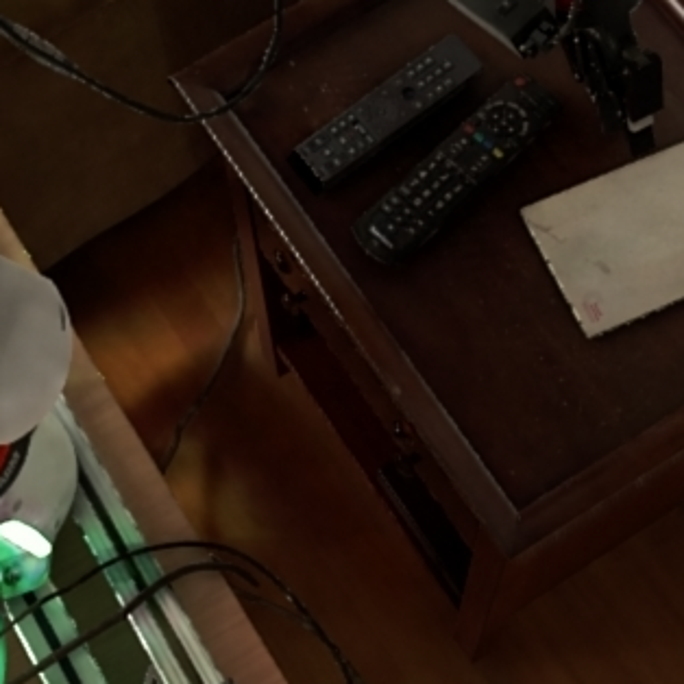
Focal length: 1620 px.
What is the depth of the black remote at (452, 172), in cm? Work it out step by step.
True span ≈ 21.1 cm
Opposite edges: (368, 253), (544, 87)
Apparent span = √((544 - 368)² + (253 - 87)²) = 242 px
Distance from the camera = focal length · true span / apparent span = 1620 · 21.1 / 242 = 141.2 cm
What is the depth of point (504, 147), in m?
1.35
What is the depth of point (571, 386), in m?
1.29
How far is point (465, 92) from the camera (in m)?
1.40
